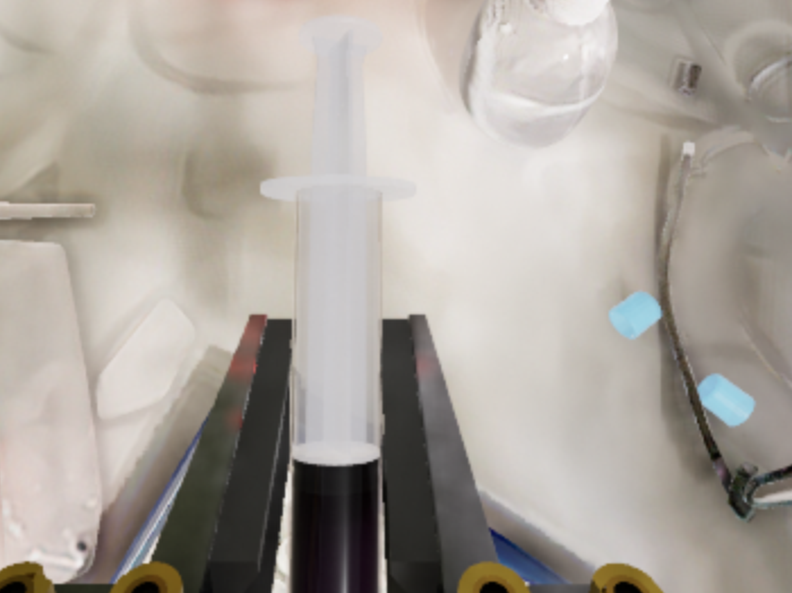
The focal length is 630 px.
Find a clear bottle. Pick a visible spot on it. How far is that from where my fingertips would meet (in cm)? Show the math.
Where the fingertips would meet: pixel (338, 355), depth: about 16.0 cm
Clear bottle: pixel (553, 69), depth: about 25.0 cm
Ahead = object depth - fingertip depth = 25.0 - 16.0 = 9.0 cm
Right of the fingertips: about 8.3 cm
Down from the fingertips: about -9.3 cm
Straight-line distance = sqrt(ahead^2 + right^2 + down^2) = sqrt(9.0^2 + 8.3^2 + (-9.3)^2) = 15.4 cm
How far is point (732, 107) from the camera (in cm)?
32.0
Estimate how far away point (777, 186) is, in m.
0.305
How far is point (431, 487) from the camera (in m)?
0.108
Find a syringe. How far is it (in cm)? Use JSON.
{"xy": [329, 247], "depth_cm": 14.1}
